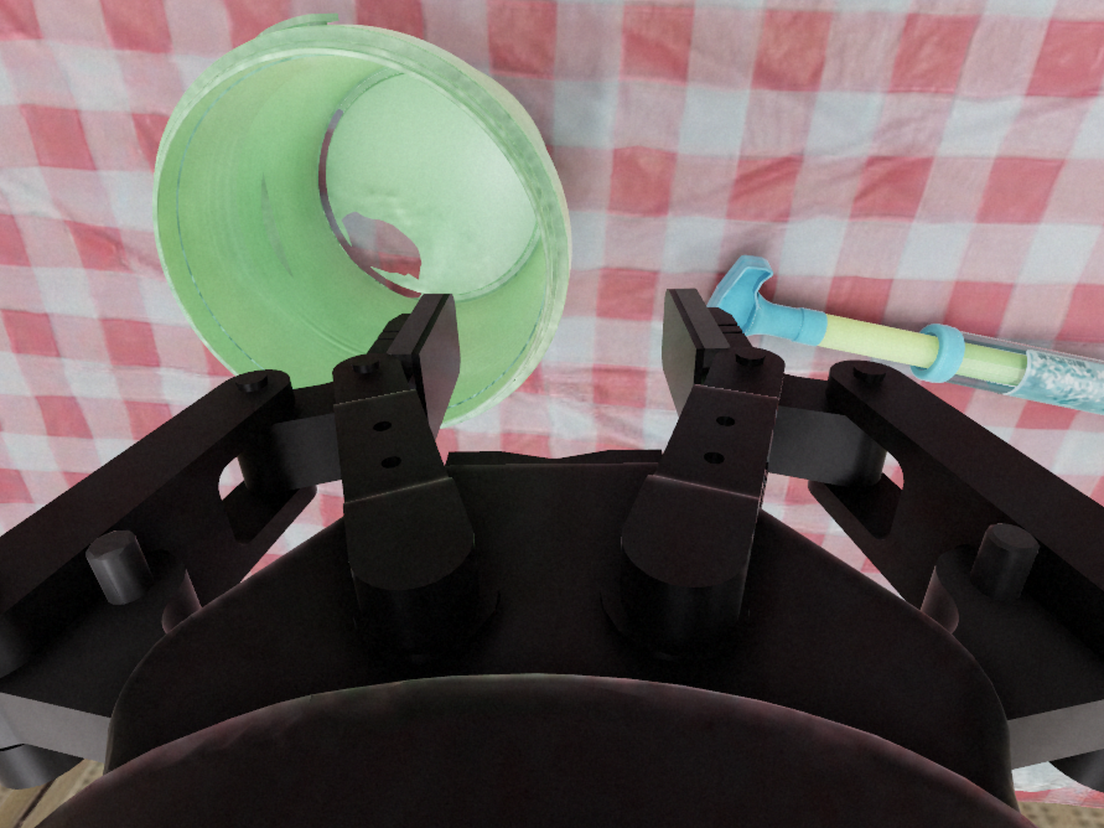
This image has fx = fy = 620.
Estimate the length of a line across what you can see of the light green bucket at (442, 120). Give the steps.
Real span ≈ 14.1 cm
Edge pixels: (156, 160), (571, 268)
Span in the image = √((571 − 156)² + (268 − 160)²) = 429 px
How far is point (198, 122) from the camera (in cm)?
20.3
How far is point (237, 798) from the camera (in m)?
0.024
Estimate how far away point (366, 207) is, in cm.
32.2
